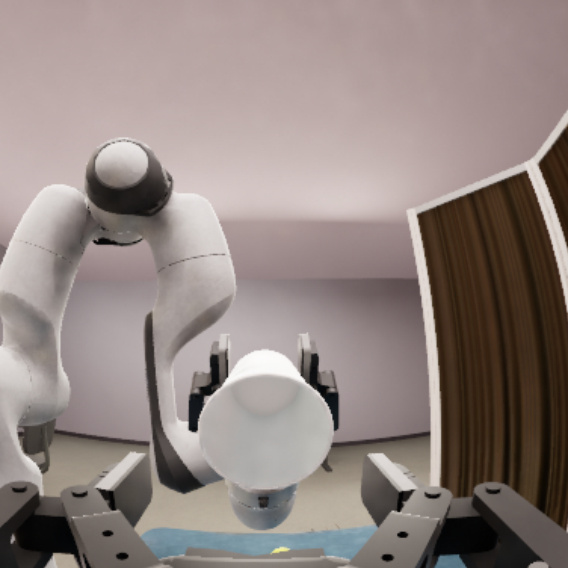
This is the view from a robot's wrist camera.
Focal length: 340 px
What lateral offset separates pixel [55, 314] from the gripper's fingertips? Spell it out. Left: twenty-seven centimetres
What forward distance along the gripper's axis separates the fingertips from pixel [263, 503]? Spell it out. Eighteen centimetres
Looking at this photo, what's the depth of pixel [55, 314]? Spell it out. Thirty-nine centimetres
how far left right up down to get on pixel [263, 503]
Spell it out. Right: one centimetre, then down: twelve centimetres
